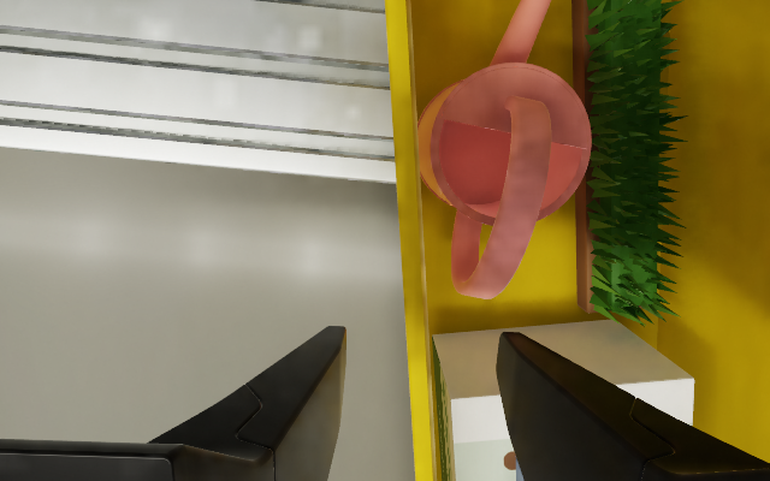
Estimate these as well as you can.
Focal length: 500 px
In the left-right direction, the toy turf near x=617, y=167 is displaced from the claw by 8.1 cm to the right.
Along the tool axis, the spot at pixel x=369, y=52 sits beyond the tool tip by 12.4 cm.
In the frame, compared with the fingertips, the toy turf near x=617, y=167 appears higher.
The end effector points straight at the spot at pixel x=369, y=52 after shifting 1.5 cm to the left and 7.0 cm up.
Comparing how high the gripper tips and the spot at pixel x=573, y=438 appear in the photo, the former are higher.
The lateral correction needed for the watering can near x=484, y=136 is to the right.
